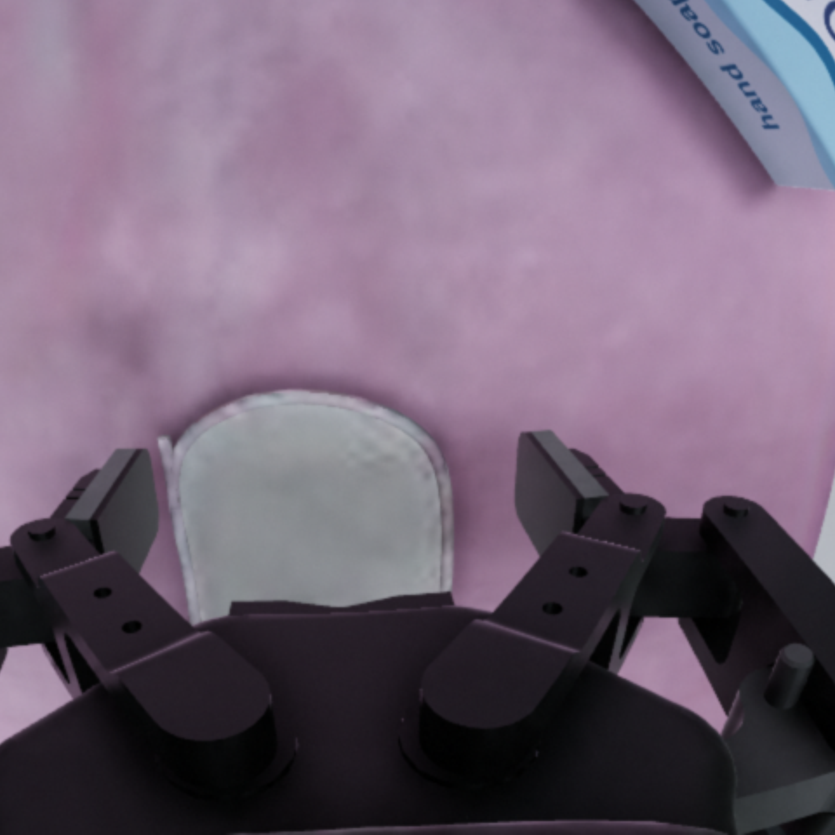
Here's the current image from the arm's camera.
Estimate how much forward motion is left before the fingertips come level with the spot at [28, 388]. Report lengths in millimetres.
It's 30 millimetres.
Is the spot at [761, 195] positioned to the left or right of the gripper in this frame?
That's right.
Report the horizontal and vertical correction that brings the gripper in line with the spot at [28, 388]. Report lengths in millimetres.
The move is 90 millimetres left and 10 millimetres up.
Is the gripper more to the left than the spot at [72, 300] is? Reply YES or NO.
NO
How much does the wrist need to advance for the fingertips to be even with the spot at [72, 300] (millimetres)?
29 millimetres forward.
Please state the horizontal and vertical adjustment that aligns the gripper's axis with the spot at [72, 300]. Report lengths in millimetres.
The alignment correction needed for the spot at [72, 300] in the gripper's frame is 73 millimetres left and 37 millimetres up.
